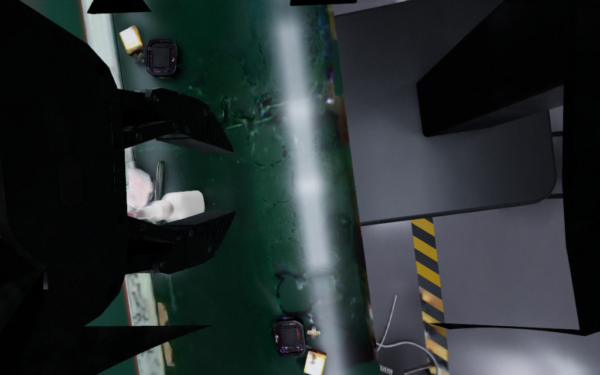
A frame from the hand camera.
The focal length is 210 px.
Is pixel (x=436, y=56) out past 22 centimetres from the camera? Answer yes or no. Yes
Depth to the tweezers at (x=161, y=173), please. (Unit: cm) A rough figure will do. About 27 centimetres
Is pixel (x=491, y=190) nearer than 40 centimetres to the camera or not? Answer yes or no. No
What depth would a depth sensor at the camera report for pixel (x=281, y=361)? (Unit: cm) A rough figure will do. About 27 centimetres
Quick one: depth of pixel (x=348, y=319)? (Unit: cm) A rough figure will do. About 27 centimetres
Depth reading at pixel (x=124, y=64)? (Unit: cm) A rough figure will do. About 28 centimetres
